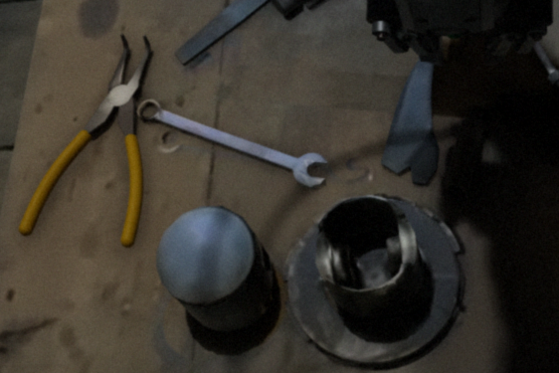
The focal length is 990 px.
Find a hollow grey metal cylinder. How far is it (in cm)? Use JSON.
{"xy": [387, 269], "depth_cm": 59.8}
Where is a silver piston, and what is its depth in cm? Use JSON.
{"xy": [201, 260], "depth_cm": 56.7}
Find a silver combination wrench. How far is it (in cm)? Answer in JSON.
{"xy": [302, 170], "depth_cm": 64.9}
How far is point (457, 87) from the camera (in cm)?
67.0
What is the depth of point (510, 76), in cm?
66.8
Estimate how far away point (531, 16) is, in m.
0.483
